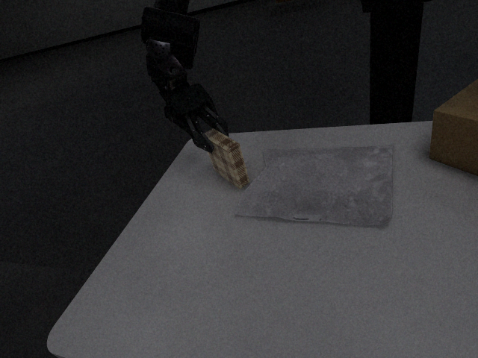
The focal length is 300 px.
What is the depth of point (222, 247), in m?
0.531
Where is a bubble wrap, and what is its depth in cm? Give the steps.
Position in the image: (362, 171)
Opposite edges: (249, 185), (392, 185)
Size in pixels = 392 - 249 = 143 px
True size ~ 26.9 cm
Depth = focal length * true size / size in pixels = 300 * 26.9 / 143 = 56.4 cm
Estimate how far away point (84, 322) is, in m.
0.486
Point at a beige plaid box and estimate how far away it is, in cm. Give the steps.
Position in the image: (224, 159)
Opposite edges: (219, 132), (233, 185)
Size in pixels = sqrt((233 - 219)**2 + (185 - 132)**2) = 55 px
True size ~ 11.8 cm
Depth = focal length * true size / size in pixels = 300 * 11.8 / 55 = 64.4 cm
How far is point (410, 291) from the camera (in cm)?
39.5
